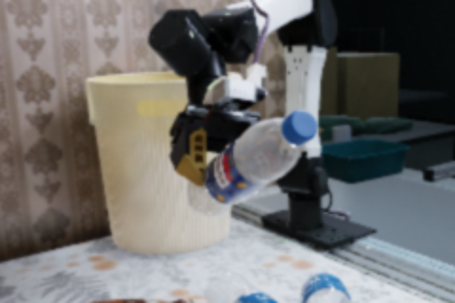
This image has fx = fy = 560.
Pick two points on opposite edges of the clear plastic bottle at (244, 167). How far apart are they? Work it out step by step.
Actual span ~ 5.7 cm
Opposite edges: (226, 147), (261, 187)
Span in pixels = sqrt((261 - 226)**2 + (187 - 147)**2) = 53 px
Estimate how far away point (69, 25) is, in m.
1.046
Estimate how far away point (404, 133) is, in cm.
216.9
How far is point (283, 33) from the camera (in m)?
0.987
